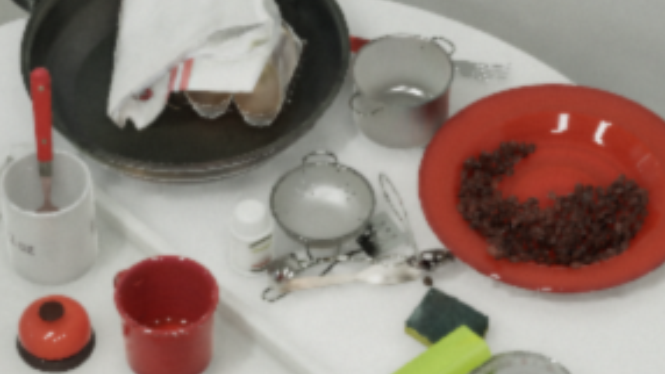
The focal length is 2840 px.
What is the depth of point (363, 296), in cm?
254.9
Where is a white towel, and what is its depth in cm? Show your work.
Position in the image: (198, 47)
Endpoints: (114, 64), (276, 6)
Apparent span = √((276 − 114)² + (64 − 6)²) = 172 px
Actual span ≈ 16.9 cm
Distance from the camera = focal length × actual span ÷ apparent span = 2840 × 16.9 ÷ 172 = 279.0 cm
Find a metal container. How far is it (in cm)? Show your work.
Position in the image: (389, 112)
Endpoints: (396, 148), (405, 32)
Apparent span = √((405 − 396)² + (148 − 32)²) = 116 px
Actual span ≈ 11.2 cm
Distance from the camera = focal length × actual span ÷ apparent span = 2840 × 11.2 ÷ 116 = 274.2 cm
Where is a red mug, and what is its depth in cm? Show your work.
Position in the image: (180, 317)
Endpoints: (120, 320), (213, 320)
Apparent span = 213 − 120 = 93 px
Actual span ≈ 8.0 cm
Distance from the camera = focal length × actual span ÷ apparent span = 2840 × 8.0 ÷ 93 = 244.3 cm
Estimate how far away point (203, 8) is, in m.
2.664
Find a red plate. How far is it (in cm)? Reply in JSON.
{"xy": [647, 152], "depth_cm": 262.3}
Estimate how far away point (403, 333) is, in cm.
252.0
